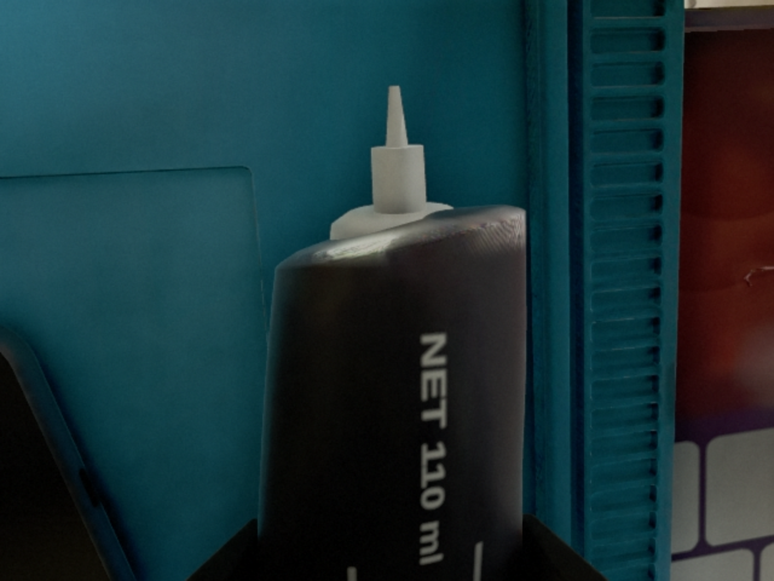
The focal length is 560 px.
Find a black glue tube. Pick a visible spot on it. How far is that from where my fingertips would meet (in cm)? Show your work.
Where the fingertips would meet: at (392, 541), depth ≈ 10.7 cm
Black glue tube: at (439, 306), depth ≈ 6.8 cm
Forward = object depth - fingertip depth = 6.8 - 10.7 = -3.9 cm
Right of the fingertips ≈ 0.5 cm
Down from the fingertips ≈ -4.6 cm
Distance = √(forward² + right² + down²) = √((-3.9)² + 0.5² + (-4.6)²) = 6.1 cm
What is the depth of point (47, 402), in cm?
10.5
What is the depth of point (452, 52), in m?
0.111
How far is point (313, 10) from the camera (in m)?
0.106
